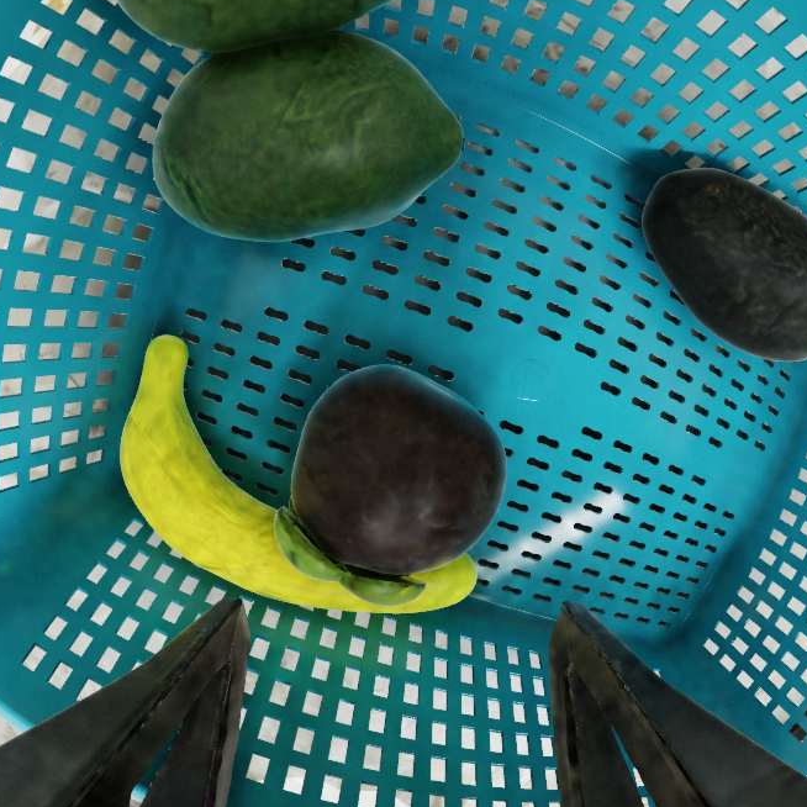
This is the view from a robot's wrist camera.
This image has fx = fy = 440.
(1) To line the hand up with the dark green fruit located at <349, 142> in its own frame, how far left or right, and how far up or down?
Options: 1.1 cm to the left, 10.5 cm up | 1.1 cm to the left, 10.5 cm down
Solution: 1.1 cm to the left, 10.5 cm up
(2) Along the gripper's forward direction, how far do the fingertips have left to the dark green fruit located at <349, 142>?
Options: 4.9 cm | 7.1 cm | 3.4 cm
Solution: 3.4 cm
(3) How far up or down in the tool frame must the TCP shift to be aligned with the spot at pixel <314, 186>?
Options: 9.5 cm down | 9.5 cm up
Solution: 9.5 cm up
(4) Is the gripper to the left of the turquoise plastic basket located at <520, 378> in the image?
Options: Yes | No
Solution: Yes
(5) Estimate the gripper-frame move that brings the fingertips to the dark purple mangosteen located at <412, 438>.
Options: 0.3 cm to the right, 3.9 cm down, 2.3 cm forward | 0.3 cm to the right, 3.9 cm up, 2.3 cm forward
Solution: 0.3 cm to the right, 3.9 cm up, 2.3 cm forward
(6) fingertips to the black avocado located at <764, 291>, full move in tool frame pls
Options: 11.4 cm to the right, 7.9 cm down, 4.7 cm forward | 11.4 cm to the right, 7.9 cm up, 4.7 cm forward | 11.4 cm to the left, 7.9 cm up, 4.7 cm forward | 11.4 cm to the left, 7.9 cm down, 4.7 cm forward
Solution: 11.4 cm to the right, 7.9 cm up, 4.7 cm forward
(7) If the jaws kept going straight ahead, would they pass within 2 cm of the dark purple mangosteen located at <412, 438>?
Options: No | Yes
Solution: No
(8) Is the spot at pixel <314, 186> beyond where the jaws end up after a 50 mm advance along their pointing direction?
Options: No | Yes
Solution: No
